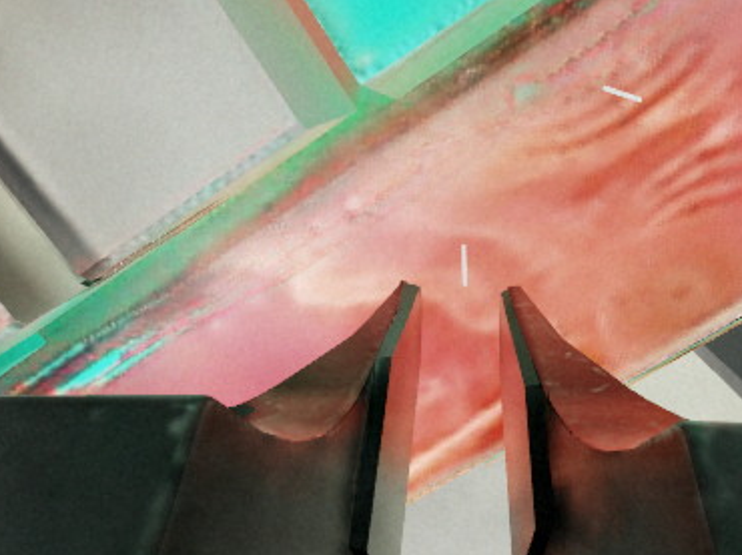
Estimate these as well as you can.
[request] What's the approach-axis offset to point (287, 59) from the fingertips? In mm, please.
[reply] 8 mm
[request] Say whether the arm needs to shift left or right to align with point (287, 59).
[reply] left
